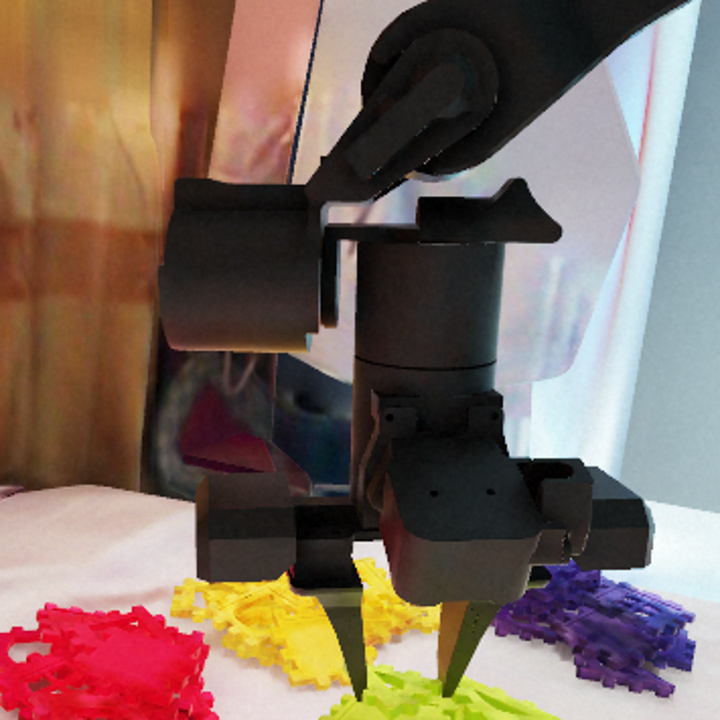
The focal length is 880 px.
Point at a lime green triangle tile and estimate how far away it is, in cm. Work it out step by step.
Position in the image: (386, 698)
Opposite edges: (367, 688), (429, 702)
Apparent size = sqrt((429 - 367)^2 + (702 - 688)^2) = 64 px
Real size ≈ 2.8 cm
Depth = focal length * real size / apparent size = 880 * 2.8 / 64 = 38.5 cm
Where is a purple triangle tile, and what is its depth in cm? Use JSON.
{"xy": [652, 684], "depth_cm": 47.9}
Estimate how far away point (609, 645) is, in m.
0.51
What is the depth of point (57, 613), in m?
0.49
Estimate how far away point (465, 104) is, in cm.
29.3
